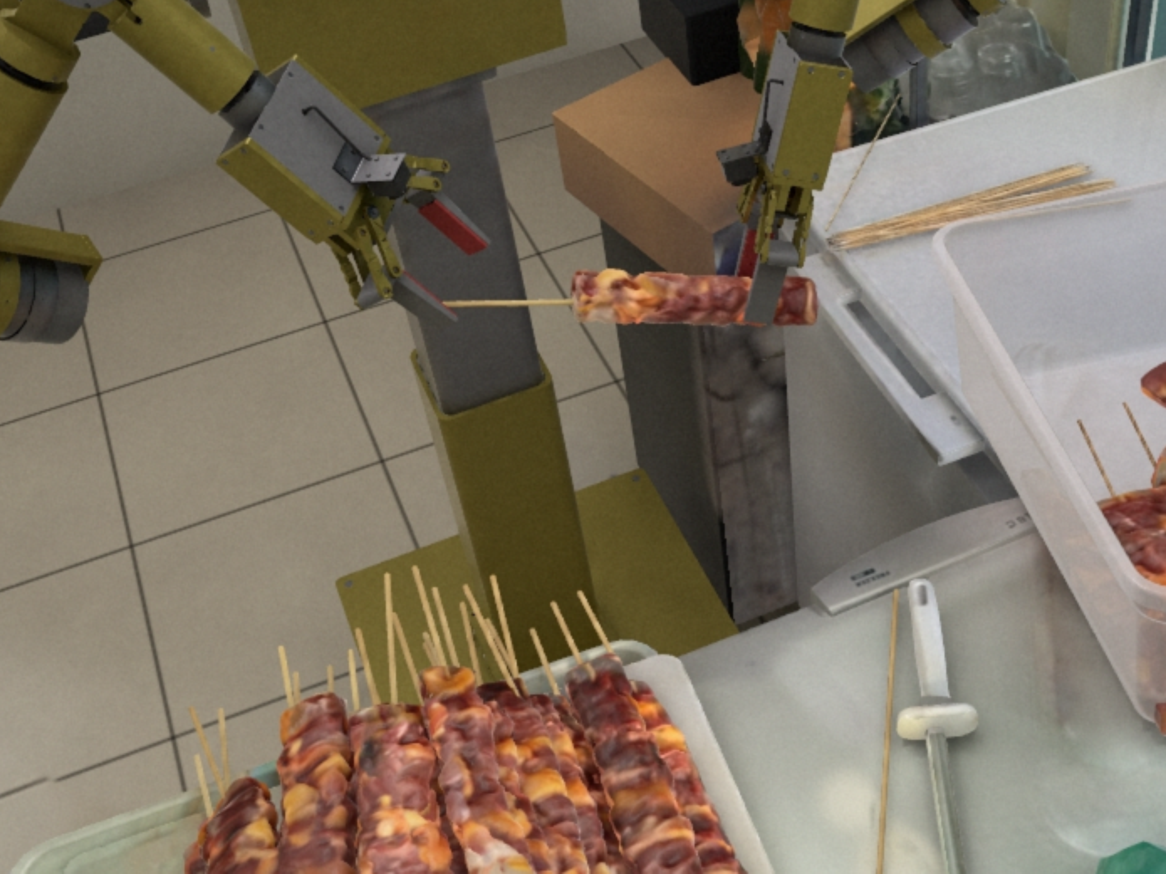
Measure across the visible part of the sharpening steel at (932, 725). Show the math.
Real span ~ 6.0 cm
Endpoints: (897, 723), (974, 729)
Span in the image = sqrt((974 - 897)**2 + (729 - 723)**2) = 77 px
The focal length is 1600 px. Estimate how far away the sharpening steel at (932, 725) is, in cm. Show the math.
Distance = focal length * real span / span in the image = 1600 * 6.0 / 77 = 124.7 cm
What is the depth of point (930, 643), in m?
1.244
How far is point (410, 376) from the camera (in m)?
3.137
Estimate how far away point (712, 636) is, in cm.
222.4
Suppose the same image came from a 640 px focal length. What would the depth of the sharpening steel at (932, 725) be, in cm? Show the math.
Distance = focal length * real span / span in the image = 640 * 6.0 / 77 = 49.9 cm
